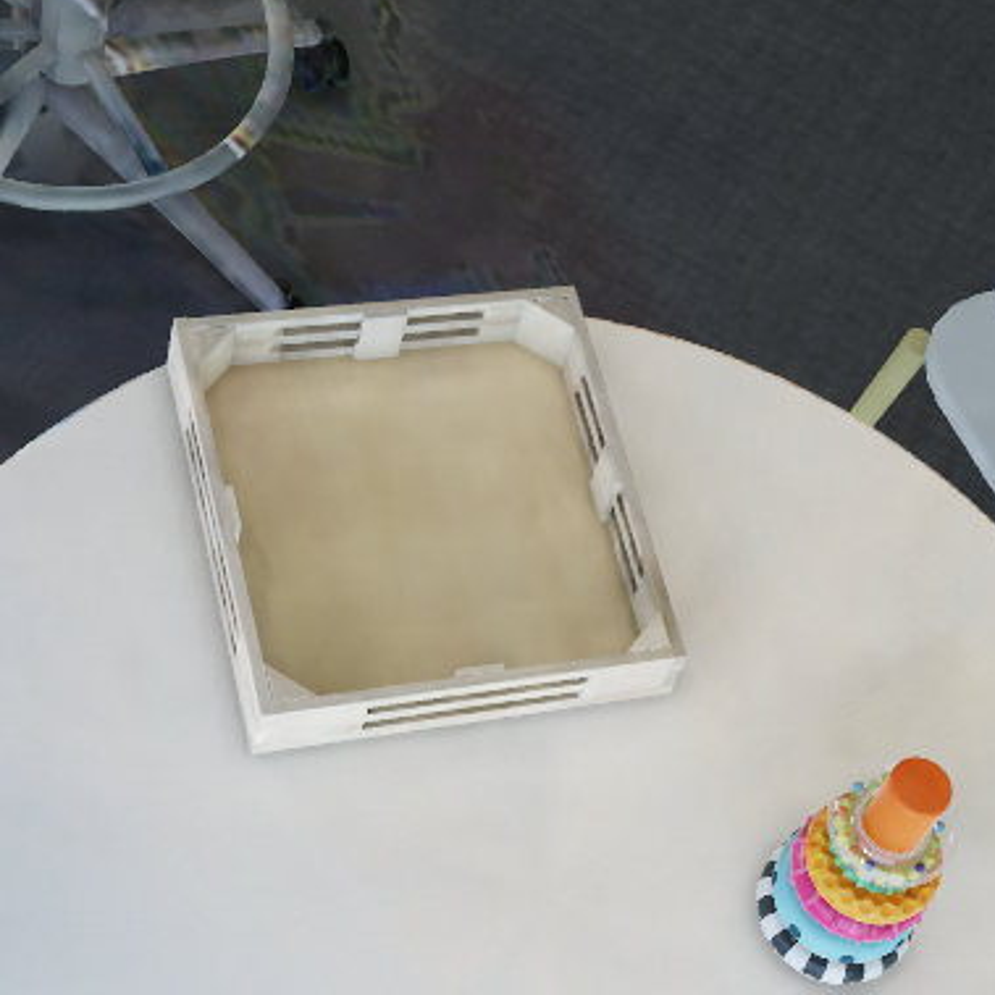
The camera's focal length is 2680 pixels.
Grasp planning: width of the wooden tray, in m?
0.3 m

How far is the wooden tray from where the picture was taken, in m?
1.8 m

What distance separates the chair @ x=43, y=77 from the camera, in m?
3.0 m

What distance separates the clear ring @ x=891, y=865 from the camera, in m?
1.6 m

